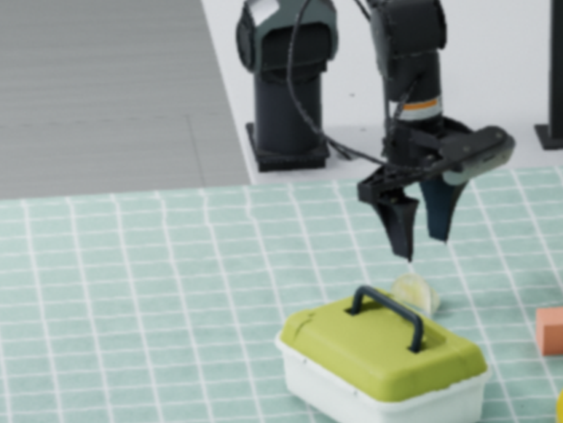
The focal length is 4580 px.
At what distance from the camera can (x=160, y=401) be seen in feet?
14.264

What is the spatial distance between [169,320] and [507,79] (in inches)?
27.32

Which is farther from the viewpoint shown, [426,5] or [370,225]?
[370,225]

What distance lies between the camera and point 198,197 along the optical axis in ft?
15.619

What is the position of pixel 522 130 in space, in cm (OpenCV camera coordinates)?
(25.8, -8.7, 491.6)

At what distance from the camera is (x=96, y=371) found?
4406mm

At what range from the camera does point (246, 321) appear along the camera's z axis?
4497 mm

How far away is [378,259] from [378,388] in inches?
16.67

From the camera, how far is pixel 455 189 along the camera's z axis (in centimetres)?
448.7

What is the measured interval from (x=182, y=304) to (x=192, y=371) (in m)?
0.146

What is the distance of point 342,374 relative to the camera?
4.255m

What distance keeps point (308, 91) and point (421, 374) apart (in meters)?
0.643

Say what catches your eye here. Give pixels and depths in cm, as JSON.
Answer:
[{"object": "storage box", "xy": [420, 395], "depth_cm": 422.3}]

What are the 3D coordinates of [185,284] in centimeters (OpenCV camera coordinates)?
(-9.6, 7.3, 457.4)

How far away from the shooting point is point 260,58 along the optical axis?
4767 mm

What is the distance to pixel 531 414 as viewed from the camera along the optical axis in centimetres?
431.4
